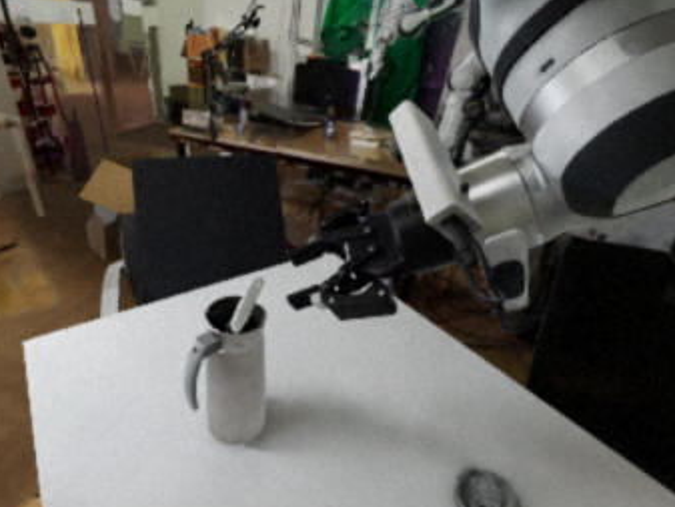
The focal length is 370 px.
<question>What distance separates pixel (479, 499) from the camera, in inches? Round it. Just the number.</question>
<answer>22</answer>
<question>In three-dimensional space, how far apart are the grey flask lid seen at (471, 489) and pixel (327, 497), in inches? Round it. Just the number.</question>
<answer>8</answer>
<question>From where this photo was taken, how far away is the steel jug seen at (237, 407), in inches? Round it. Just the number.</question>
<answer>20</answer>
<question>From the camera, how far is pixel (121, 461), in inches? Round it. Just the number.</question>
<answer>20</answer>
